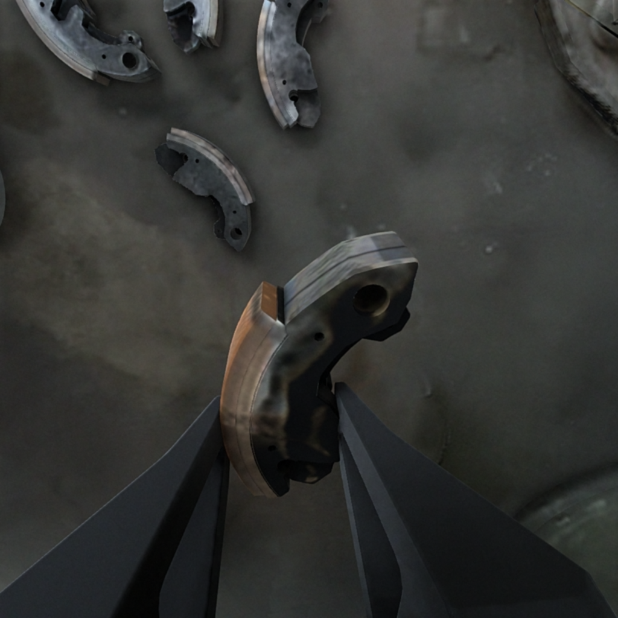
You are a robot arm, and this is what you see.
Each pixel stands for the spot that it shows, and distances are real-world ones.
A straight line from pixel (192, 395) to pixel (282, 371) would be 26 cm long.
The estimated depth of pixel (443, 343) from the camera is 32 cm.
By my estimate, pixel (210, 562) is 9 cm from the camera.
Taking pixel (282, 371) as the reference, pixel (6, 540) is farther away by 29 cm.
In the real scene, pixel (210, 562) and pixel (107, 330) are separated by 26 cm, point to point.
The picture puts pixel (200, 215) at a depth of 28 cm.
